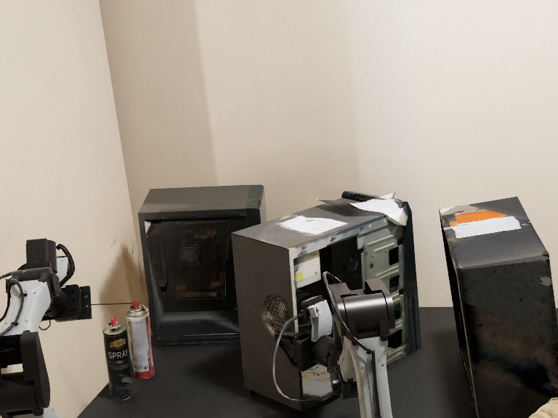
Q1. how long is the black spray can seen at (x=113, y=336) actually, not in the image
Reply in plain English.
A1. End to end, the black spray can seen at (x=113, y=336) spans about 0.19 m.

Q2. What's the minimum gripper opening that fits around the black spray can seen at (x=113, y=336)? Reply in plain English.
A2. In reality, the black spray can seen at (x=113, y=336) is 0.05 m wide.

Q3. Give me the range from the camera to the black spray can seen at (x=113, y=336). Reply in plain English.
A3. The range from the camera to the black spray can seen at (x=113, y=336) is 2.19 m.

